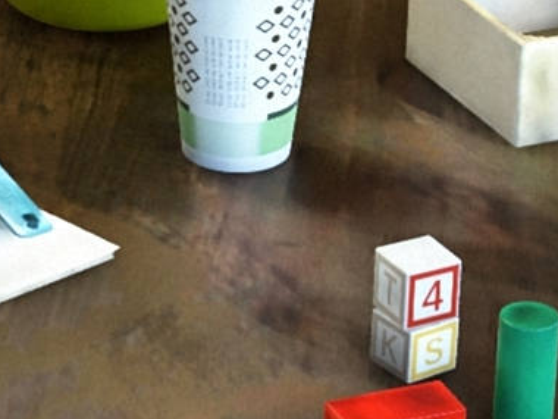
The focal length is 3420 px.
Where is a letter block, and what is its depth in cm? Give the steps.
Pixel: (395, 343)
Endpoints: (371, 342), (456, 353)
Apparent size = √((456 - 371)² + (353 - 342)²) = 86 px
Actual size ≈ 4.2 cm
Distance = focal length × actual size / apparent size = 3420 × 4.2 / 86 = 167.0 cm
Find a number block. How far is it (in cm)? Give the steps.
Pixel: (425, 288)
Endpoints: (414, 327), (419, 238)
Apparent size = √((419 - 414)² + (327 - 238)²) = 89 px
Actual size ≈ 4.5 cm
Distance = focal length × actual size / apparent size = 3420 × 4.5 / 89 = 172.9 cm
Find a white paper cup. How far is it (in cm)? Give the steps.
Pixel: (254, 78)
Endpoints: (172, 49), (305, 49)
Apparent size = 305 - 172 = 133 px
Actual size ≈ 7.2 cm
Distance = focal length × actual size / apparent size = 3420 × 7.2 / 133 = 185.1 cm
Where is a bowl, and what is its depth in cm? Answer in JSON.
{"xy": [90, 0], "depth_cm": 199.0}
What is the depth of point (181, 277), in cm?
175.2
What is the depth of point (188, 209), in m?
1.820
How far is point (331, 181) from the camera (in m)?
1.852
